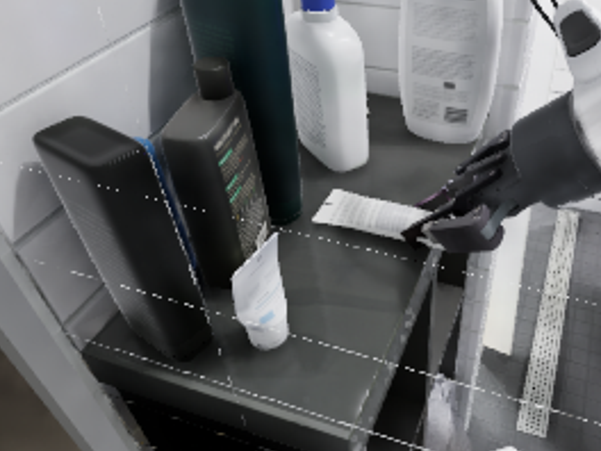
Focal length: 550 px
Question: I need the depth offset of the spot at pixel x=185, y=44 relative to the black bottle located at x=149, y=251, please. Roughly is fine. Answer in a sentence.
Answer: The spot at pixel x=185, y=44 sits 0.12 meters further back.

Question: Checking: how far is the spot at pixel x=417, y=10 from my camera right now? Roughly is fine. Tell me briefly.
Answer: 0.53 meters.

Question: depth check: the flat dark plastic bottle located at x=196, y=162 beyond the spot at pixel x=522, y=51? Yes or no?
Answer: No

